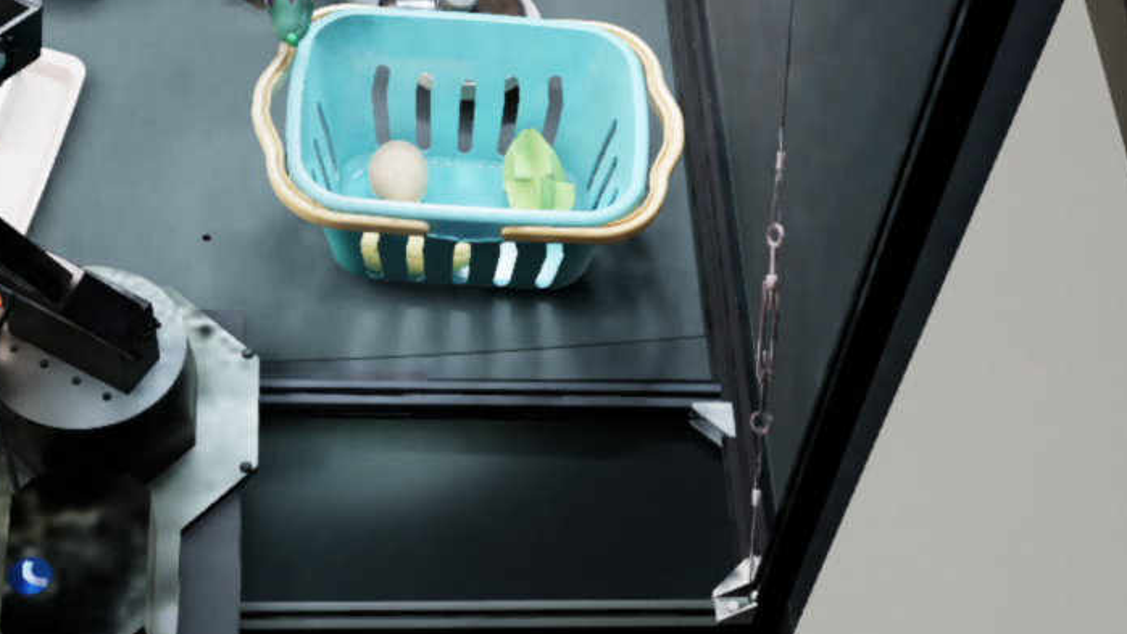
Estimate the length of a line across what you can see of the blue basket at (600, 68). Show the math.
True span: about 28.4 cm
Edges: (256, 133), (677, 164)
Apparent span = sqrt((677 - 256)^2 + (164 - 133)^2) = 422 px
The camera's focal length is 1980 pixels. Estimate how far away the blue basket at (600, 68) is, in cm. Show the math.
Depth = focal length * true span / apparent span = 1980 * 28.4 / 422 = 133.3 cm
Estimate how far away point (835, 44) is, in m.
1.159
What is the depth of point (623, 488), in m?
1.361
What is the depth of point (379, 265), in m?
1.404
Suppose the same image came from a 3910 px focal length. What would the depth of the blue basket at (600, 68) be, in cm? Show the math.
Depth = focal length * true span / apparent span = 3910 * 28.4 / 422 = 263.1 cm
